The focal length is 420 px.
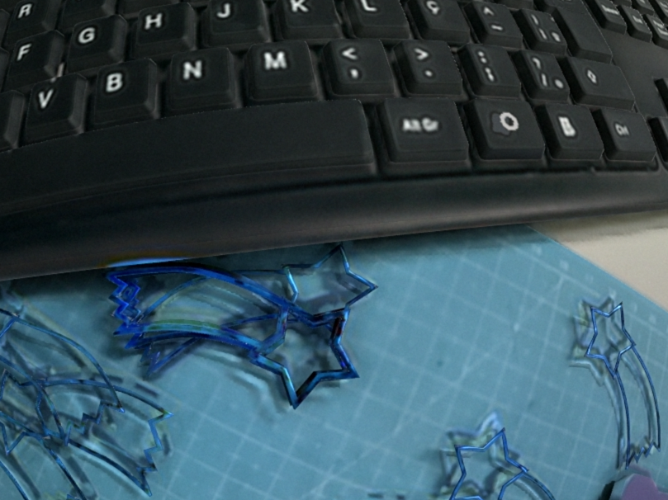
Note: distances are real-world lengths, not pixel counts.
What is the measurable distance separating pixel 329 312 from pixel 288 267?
14mm

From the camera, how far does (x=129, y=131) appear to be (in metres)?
0.081

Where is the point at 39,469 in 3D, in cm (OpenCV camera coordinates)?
(-6.9, 5.2, 7.2)

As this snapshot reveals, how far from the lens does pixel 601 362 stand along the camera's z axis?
9.9 cm

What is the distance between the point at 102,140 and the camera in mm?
80

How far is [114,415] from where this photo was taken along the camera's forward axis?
0.263 ft

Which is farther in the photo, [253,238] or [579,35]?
[579,35]

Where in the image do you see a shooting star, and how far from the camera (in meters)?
(65, 438), 0.066 meters

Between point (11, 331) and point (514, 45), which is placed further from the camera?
point (514, 45)

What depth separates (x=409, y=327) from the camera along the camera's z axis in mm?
96

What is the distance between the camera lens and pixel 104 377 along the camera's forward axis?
0.249ft

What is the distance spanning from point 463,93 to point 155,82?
3.01 inches

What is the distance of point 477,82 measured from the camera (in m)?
0.099

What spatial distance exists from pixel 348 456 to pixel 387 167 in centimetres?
6.4

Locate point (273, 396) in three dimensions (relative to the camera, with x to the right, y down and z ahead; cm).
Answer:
(-1.3, 3.2, 8.7)

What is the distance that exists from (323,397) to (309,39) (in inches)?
3.40

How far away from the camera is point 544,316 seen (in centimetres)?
10.1
